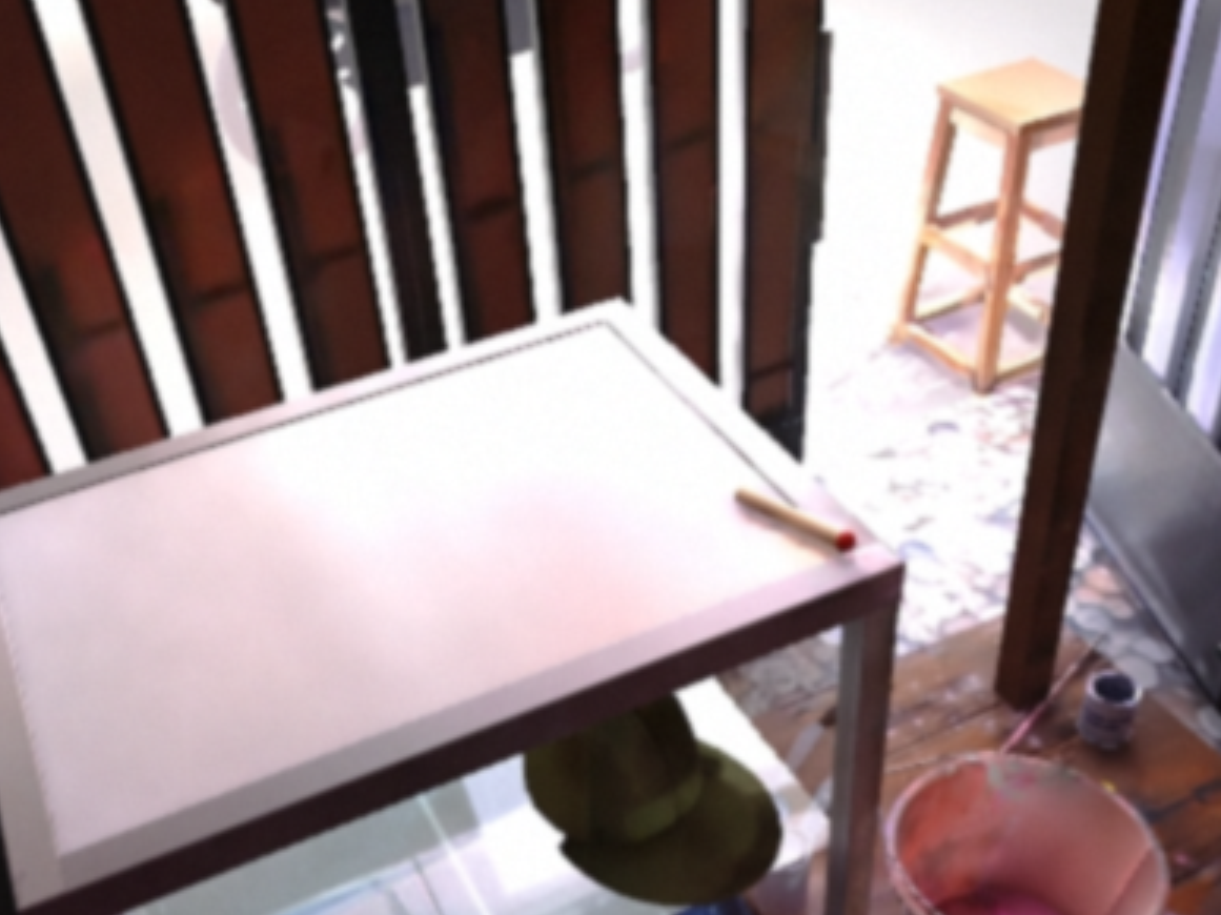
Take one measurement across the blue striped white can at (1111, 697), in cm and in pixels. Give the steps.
Real size ≈ 8.2 cm
Opposite edges: (1097, 743), (1119, 672)
Size in pixels = √((1119 − 1097)² + (743 − 672)²) = 74 px
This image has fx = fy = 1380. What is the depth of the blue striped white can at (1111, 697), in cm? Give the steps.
Depth = focal length × real size / size in pixels = 1380 × 8.2 / 74 = 152.9 cm
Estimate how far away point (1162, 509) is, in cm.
250.4
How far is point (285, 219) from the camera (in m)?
1.788
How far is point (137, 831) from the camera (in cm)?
76.6
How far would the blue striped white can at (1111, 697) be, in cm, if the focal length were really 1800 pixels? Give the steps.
Depth = focal length × real size / size in pixels = 1800 × 8.2 / 74 = 199.5 cm
